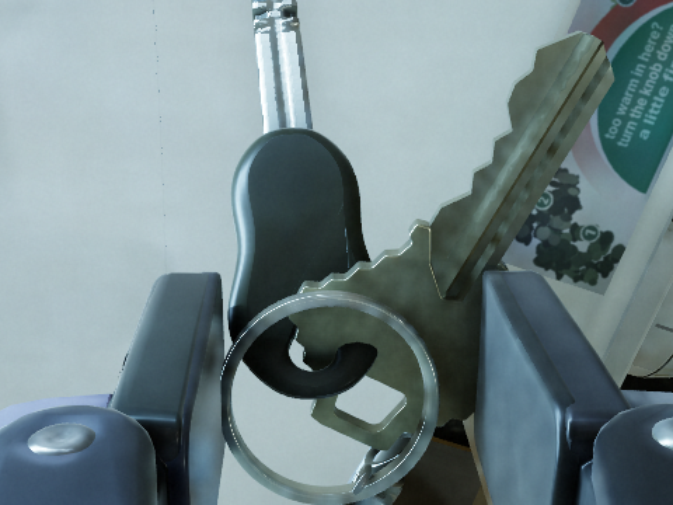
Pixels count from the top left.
From where the picture was taken, the keys near <292, 277> is about 4.6 in away.
In camera coordinates, the point at <283, 9> has a depth of 5.5 in.
Of the point at <599, 317> and the point at <533, 317>, the more distant from the viewpoint is the point at <599, 317>.
The z-distance from the camera to the point at <152, 307> is 3.9 in.
The segment joining the keys near <292, 277> and the point at <283, 9> has a length of 1.7 in.
